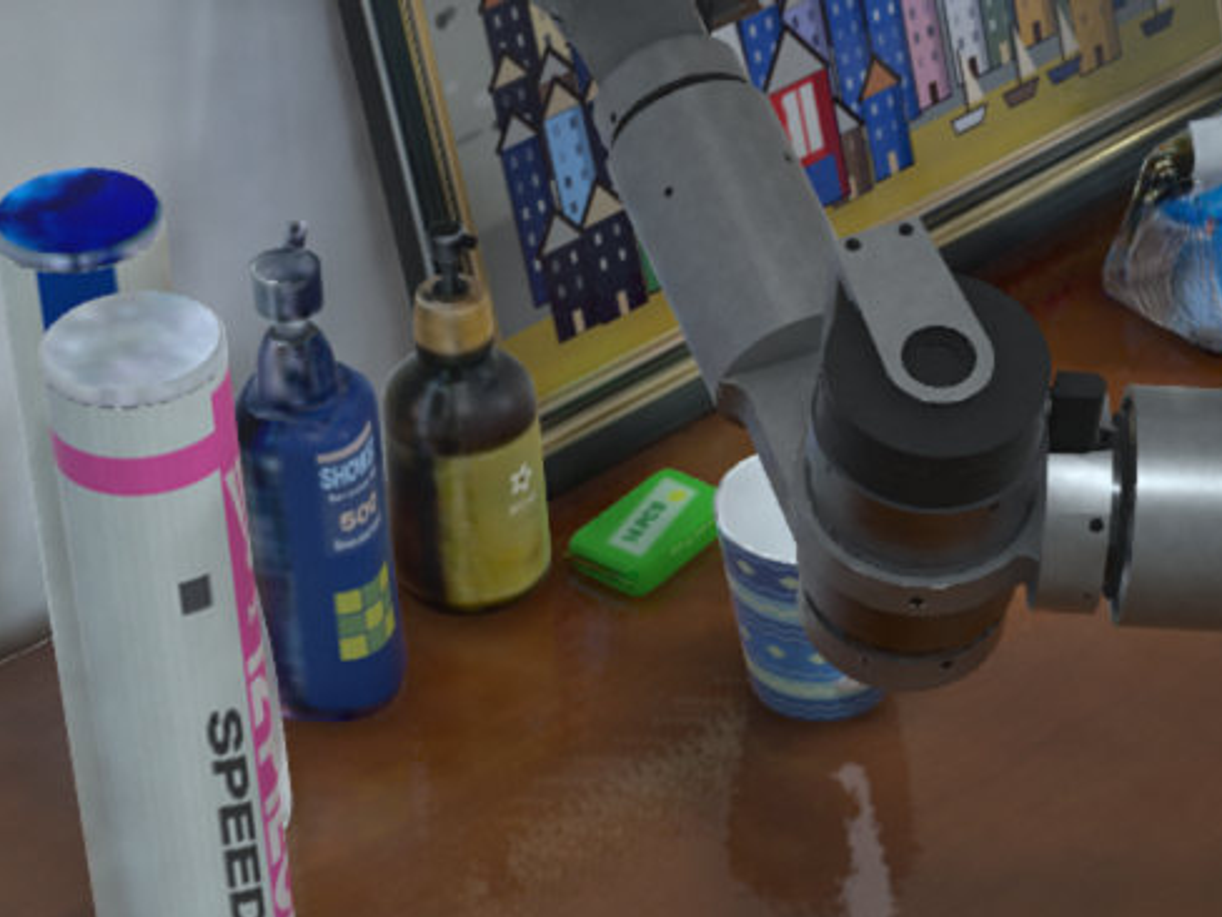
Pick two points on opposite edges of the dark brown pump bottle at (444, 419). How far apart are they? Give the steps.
Physical size ~ 7.4 cm
Edge pixels: (383, 425), (538, 411)
Size in the image = sqrt((538 - 383)**2 + (425 - 411)**2) = 156 px
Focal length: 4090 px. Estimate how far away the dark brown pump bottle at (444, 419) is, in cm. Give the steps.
Distance = focal length * physical size / size in the image = 4090 * 7.4 / 156 = 194.0 cm
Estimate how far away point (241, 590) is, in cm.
153.8
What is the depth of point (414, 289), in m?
1.982
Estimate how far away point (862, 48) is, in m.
2.139
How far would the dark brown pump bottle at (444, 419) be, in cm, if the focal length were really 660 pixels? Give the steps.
Distance = focal length * physical size / size in the image = 660 * 7.4 / 156 = 31.3 cm
